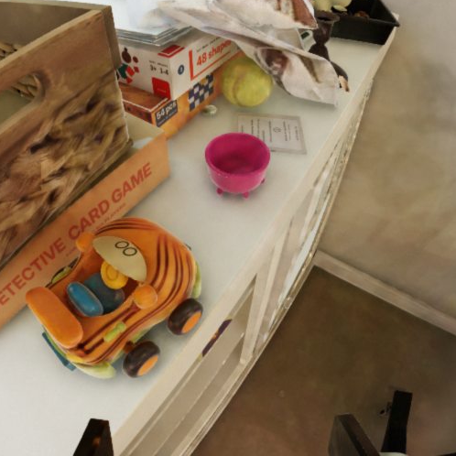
Prompt: If I'm the end effector, what's the offset to the orange toy car located at (80, 329) from my fingertips?
(A) right: 7.8 centimeters; up: 1.2 centimeters; forward: 6.4 centimeters
(B) left: 7.8 centimeters; up: 1.2 centimeters; forward: 6.4 centimeters
Response: B

Prompt: What about the pink cup located at (249, 160), within 60 centimeters of the jaw tips?
(A) No
(B) Yes
Response: B

Prompt: fingertips—the surface at (297, 14) distance?
(A) 31.1 centimeters
(B) 20.8 centimeters
(C) 46.7 centimeters
Response: A

Prompt: Determine whether the yellow-green ball is within 10 centimeters of the end-effector fingertips.
(A) Yes
(B) No
Response: B

